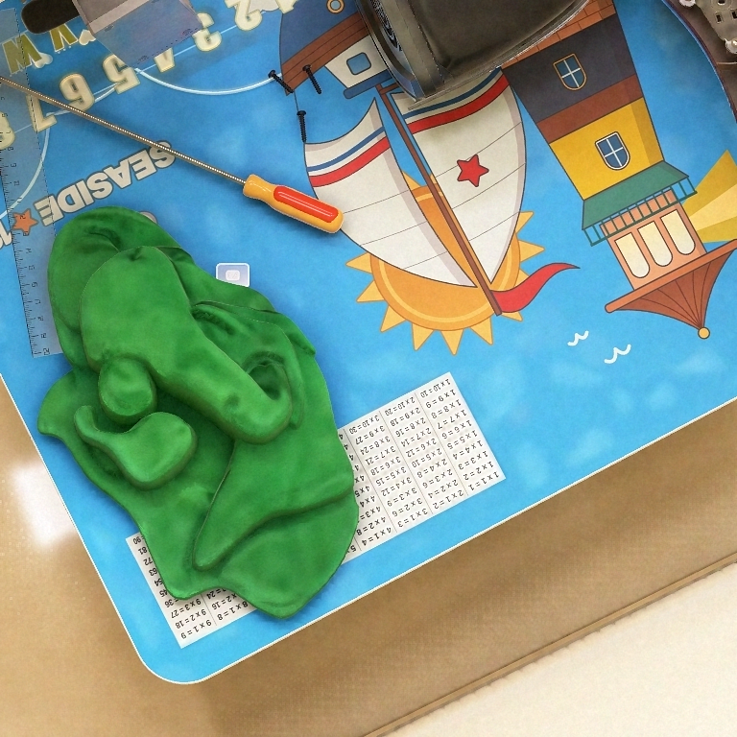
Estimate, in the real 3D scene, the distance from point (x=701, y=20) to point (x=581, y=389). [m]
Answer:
0.22 metres
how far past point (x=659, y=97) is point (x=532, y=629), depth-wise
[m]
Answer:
0.22 metres
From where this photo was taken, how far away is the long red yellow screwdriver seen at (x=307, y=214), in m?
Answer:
1.32 metres
